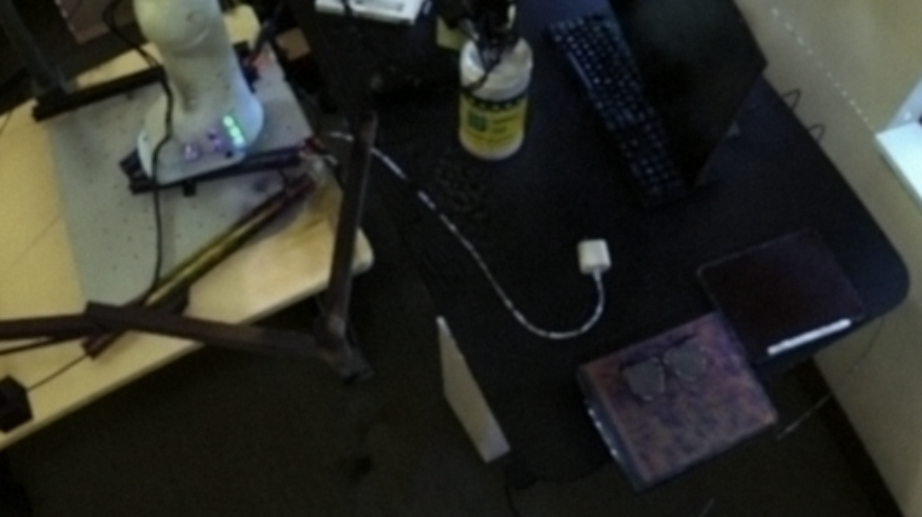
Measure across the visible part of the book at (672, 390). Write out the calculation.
Actual size ≈ 19.7 cm
Opposite edges: (647, 340), (707, 459)
Size in pixels = sqrt((707 - 647)^2 + (459 - 340)^2) = 133 px
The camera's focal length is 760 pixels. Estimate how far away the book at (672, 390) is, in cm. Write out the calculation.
Depth = focal length * actual size / size in pixels = 760 * 19.7 / 133 = 112.6 cm
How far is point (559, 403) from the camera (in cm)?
111.1
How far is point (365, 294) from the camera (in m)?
1.94
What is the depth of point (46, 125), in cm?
117.6
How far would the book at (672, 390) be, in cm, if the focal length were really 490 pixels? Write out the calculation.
Depth = focal length * actual size / size in pixels = 490 * 19.7 / 133 = 72.6 cm
